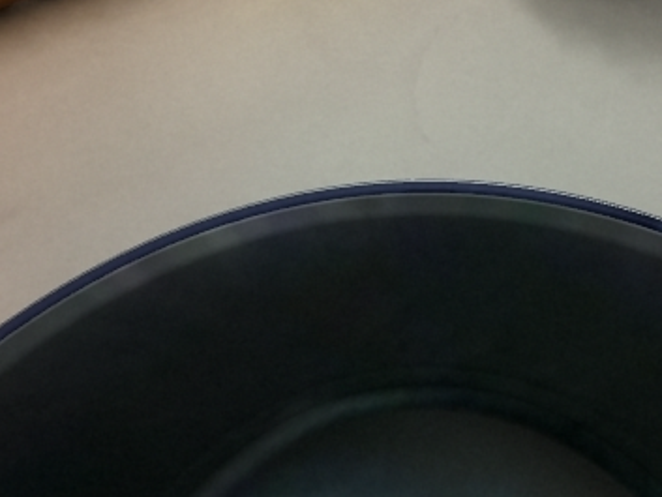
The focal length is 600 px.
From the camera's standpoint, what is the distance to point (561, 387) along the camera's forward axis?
0.429 feet

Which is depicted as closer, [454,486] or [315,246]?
[315,246]

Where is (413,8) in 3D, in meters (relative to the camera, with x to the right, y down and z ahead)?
(0.032, -0.092, 0.225)

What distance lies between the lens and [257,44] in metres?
0.23

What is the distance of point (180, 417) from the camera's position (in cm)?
12.7

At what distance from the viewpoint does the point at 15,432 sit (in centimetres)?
9.9

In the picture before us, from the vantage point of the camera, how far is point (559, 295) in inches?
3.96

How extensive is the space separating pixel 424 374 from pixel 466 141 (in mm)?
84

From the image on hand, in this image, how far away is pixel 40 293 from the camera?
7.63 inches

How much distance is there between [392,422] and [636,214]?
9.0cm

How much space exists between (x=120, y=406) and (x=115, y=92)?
5.86 inches

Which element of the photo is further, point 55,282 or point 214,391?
point 55,282

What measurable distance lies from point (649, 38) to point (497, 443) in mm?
153

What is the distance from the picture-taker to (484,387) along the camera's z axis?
14.5 cm

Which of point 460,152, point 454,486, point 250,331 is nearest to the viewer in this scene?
point 250,331

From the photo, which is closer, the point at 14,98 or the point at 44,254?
the point at 44,254

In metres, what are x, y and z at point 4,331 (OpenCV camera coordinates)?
(-0.045, 0.011, 0.089)

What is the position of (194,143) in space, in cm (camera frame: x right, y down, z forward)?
(-4.6, -3.6, 21.1)

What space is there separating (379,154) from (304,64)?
0.05 metres

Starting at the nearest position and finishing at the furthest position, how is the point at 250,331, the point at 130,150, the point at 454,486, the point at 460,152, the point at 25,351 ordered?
the point at 25,351 → the point at 250,331 → the point at 454,486 → the point at 460,152 → the point at 130,150

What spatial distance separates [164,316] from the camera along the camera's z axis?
101 millimetres

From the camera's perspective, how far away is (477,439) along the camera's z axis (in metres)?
0.15

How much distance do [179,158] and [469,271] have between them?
135mm
